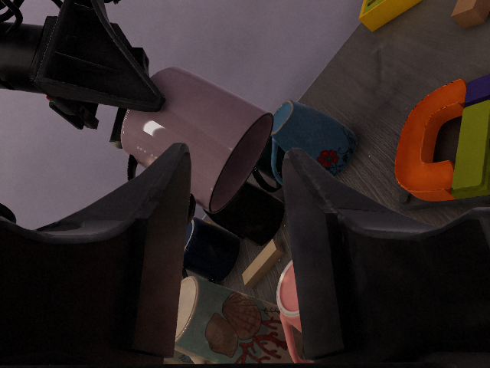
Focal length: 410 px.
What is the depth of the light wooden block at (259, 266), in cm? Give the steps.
True span ≈ 7.9 cm
Endpoints: (244, 285), (280, 243)
Span in pixels = √((280 − 244)² + (285 − 243)²) = 55 px
Distance from the camera = focal length × true span ÷ span in pixels = 410 × 7.9 ÷ 55 = 58.9 cm
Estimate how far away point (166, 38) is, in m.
0.762
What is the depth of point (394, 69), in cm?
56.5
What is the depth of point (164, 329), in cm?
10.4
